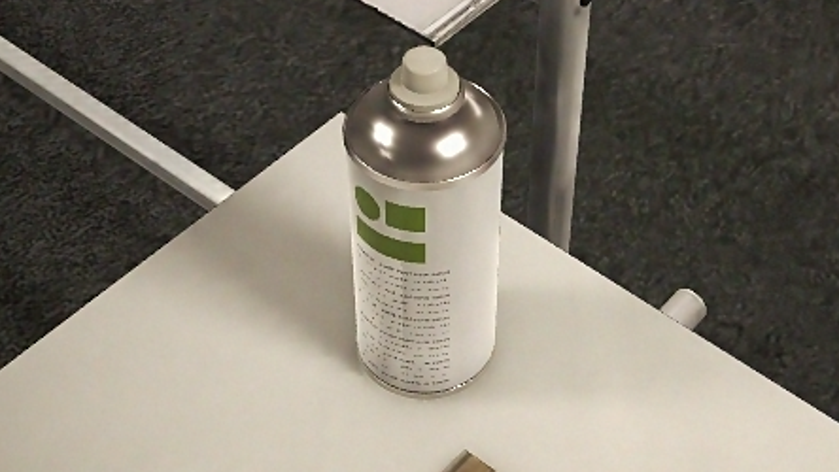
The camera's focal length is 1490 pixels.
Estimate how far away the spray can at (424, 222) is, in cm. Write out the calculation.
True size: about 6.2 cm
Endpoints: (351, 222), (500, 222)
Size in pixels = 500 - 351 = 149 px
Distance = focal length * true size / size in pixels = 1490 * 6.2 / 149 = 62.0 cm
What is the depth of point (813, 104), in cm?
191.4
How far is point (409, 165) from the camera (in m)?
0.58
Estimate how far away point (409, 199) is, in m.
0.58
